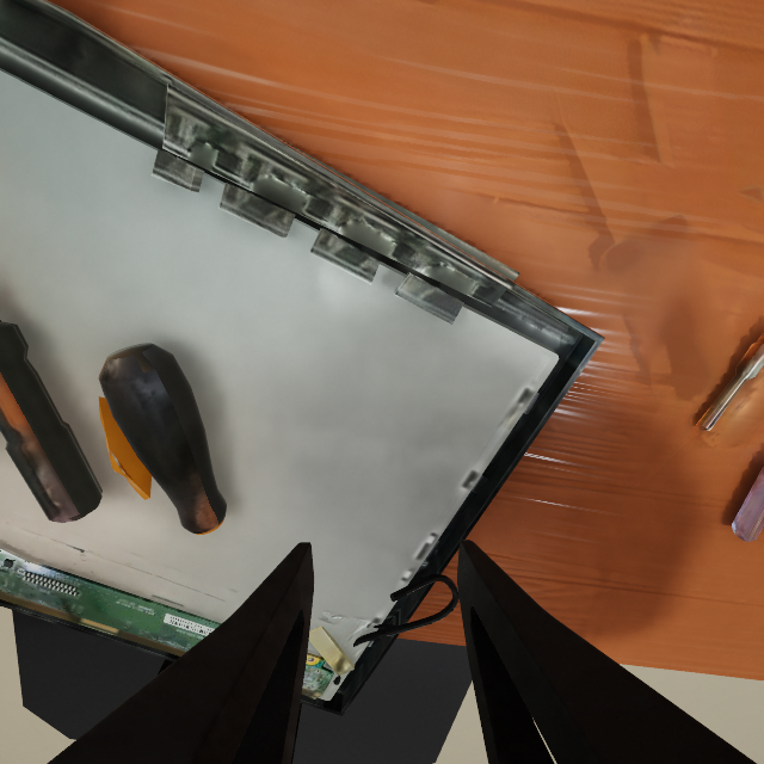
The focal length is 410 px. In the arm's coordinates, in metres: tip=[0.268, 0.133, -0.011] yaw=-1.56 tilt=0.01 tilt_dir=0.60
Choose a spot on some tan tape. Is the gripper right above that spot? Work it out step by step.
Tan tape: pixel (322, 639)
Spot straight below the gripper: (383, 444)
Offset right in the picture ≈ -0.030 m
Offset up in the picture ≈ -0.105 m
Picture right, in the arm's axes = (cos(yaw), sin(yaw)) = (cos(-1.56), sin(-1.56)) = (0.011, -1.000)
Picture up, in the arm's axes = (-sin(yaw), cos(yaw)) = (1.000, 0.011)
Move = offset right · picture right + offset up · picture up = -0.030 · (0.011, -1.000) + (-0.105) · (1.000, 0.011) = (-0.105, 0.029) m
Target = tip + move = (0.268, 0.133) + (-0.105, 0.029) = (0.163, 0.162) m
Length of the move = √((-0.105)² + 0.029²) = 0.109 m
Lined up (within 0.02 m)? 0.109 ≥ 0.02, so no
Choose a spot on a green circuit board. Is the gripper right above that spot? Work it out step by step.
Green circuit board: pixel (72, 596)
Spot straight below the gripper: (383, 444)
Offset right in the picture ≈ -0.143 m
Offset up in the picture ≈ -0.075 m
Picture right, in the arm's axes = (cos(yaw), sin(yaw)) = (cos(-1.56), sin(-1.56)) = (0.011, -1.000)
Picture up, in the arm's axes = (-sin(yaw), cos(yaw)) = (1.000, 0.011)
Move = offset right · picture right + offset up · picture up = -0.143 · (0.011, -1.000) + (-0.075) · (1.000, 0.011) = (-0.077, 0.142) m
Target = tip + move = (0.268, 0.133) + (-0.077, 0.142) = (0.191, 0.275) m
Length of the move = √((-0.077)² + 0.142²) = 0.162 m
Lined up (within 0.02 m)? 0.162 ≥ 0.02, so no
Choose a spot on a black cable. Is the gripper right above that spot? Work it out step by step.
Black cable: pixel (373, 635)
Spot straight below the gripper: (383, 444)
Offset right in the picture ≈ -0.006 m
Offset up in the picture ≈ -0.099 m
Picture right, in the arm's axes = (cos(yaw), sin(yaw)) = (cos(-1.56), sin(-1.56)) = (0.011, -1.000)
Picture up, in the arm's axes = (-sin(yaw), cos(yaw)) = (1.000, 0.011)
Move = offset right · picture right + offset up · picture up = -0.006 · (0.011, -1.000) + (-0.099) · (1.000, 0.011) = (-0.099, 0.005) m
Target = tip + move = (0.268, 0.133) + (-0.099, 0.005) = (0.169, 0.138) m
Length of the move = √((-0.099)² + 0.005²) = 0.099 m
Lined up (within 0.02 m)? 0.099 ≥ 0.02, so no
